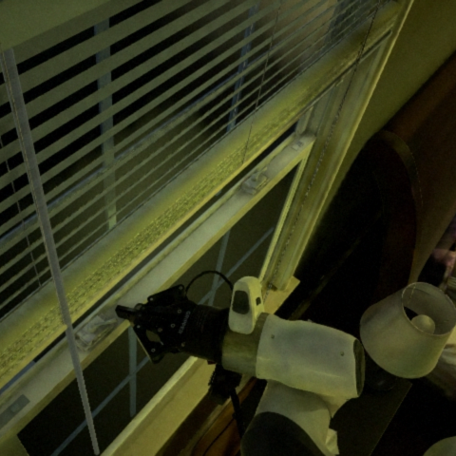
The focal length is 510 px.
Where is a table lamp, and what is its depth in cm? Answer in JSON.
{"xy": [386, 342], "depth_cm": 133.4}
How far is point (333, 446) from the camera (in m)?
1.454
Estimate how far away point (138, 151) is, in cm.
46.9
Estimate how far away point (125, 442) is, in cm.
125.0
